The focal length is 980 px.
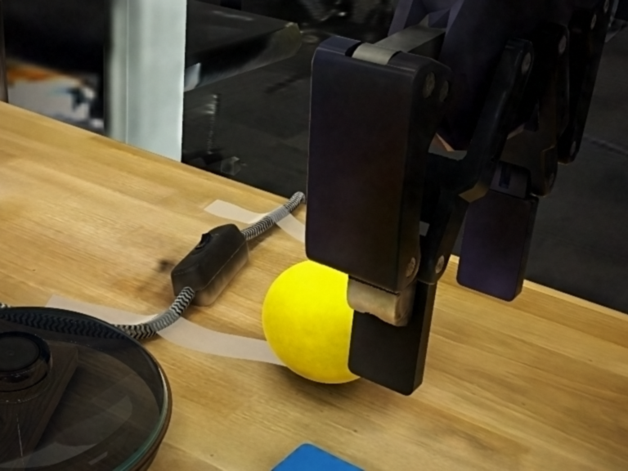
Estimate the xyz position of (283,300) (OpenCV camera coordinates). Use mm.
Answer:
(-13, 28, 418)

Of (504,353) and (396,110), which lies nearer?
(396,110)

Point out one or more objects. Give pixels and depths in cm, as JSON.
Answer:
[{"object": "lamp cable", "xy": [223, 262], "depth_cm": 50.8}]

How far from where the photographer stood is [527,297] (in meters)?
0.53

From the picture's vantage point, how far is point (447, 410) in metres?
0.43

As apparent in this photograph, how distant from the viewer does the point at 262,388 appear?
43.0 centimetres

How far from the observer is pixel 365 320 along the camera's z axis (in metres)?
0.28

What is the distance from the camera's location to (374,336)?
0.923 feet

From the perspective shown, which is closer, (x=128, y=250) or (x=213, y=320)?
(x=213, y=320)

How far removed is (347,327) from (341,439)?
46mm

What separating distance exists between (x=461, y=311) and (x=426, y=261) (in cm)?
25.8

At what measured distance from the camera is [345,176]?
0.766ft

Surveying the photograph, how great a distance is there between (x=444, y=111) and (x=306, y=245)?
49 millimetres

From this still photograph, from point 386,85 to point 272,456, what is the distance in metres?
0.21

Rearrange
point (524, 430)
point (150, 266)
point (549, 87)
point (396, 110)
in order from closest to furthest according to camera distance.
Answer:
point (396, 110), point (549, 87), point (524, 430), point (150, 266)

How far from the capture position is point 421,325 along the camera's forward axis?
10.67 inches

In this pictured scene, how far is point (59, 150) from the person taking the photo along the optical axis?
664mm

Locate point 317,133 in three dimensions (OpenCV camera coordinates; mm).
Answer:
(1, -24, 233)
